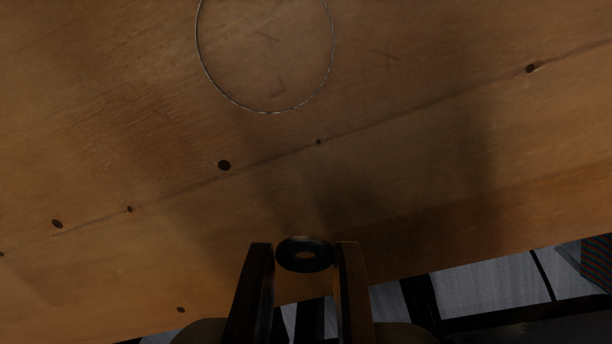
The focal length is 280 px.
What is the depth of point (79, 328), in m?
0.298
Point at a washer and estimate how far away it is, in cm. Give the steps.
Location: (284, 249)
Opposite edges: (275, 254), (333, 254)
Size in the image = 333 − 275 = 58 px
Actual size ≈ 1.8 cm
Distance from the camera = focal length × actual size / size in the image = 280 × 1.8 / 58 = 8.7 cm
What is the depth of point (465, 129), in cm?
17.6
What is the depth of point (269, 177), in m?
0.200
